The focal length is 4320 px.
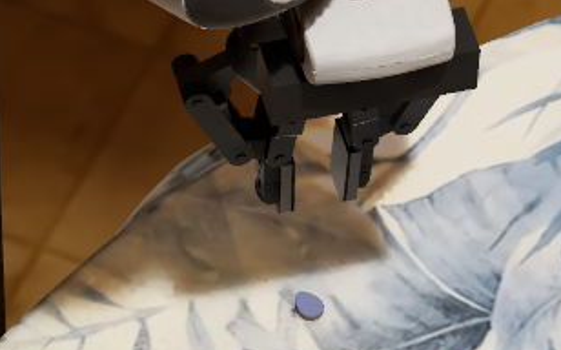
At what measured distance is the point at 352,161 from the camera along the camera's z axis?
1.957 metres

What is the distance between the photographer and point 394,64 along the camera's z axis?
5.865ft

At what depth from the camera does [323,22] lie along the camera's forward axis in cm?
178.3

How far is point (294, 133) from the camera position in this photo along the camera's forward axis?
192.1 cm

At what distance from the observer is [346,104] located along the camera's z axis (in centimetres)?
181.7

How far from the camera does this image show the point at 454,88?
182.8 centimetres

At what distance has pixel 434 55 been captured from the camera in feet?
5.880
